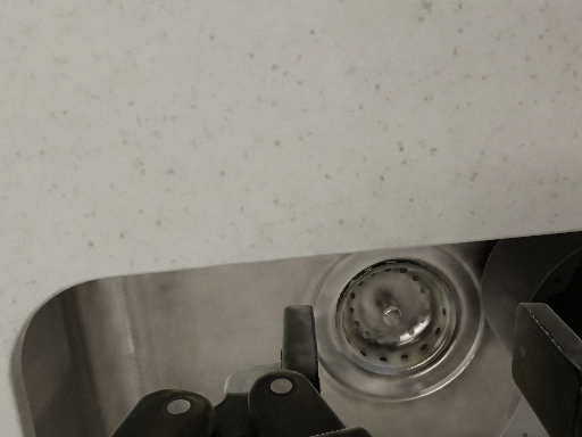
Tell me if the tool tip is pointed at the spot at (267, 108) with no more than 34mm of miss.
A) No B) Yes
A)
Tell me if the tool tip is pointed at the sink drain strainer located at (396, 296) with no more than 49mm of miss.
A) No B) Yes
A)
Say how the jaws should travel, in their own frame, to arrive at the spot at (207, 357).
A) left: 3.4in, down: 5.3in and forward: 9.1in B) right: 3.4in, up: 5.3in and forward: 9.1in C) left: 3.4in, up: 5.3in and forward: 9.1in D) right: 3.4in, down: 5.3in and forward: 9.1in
A)
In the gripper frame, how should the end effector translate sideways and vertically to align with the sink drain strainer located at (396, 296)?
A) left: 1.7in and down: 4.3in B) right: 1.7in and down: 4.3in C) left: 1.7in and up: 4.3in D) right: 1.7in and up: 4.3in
B)
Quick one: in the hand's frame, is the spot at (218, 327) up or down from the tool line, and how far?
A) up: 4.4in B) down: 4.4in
B)
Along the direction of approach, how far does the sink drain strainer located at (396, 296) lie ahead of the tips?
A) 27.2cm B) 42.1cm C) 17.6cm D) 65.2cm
A)
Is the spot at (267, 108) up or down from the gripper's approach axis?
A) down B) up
B)
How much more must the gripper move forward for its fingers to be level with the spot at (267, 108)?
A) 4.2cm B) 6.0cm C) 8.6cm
C)
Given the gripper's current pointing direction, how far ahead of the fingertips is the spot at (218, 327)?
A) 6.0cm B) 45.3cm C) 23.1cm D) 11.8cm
C)
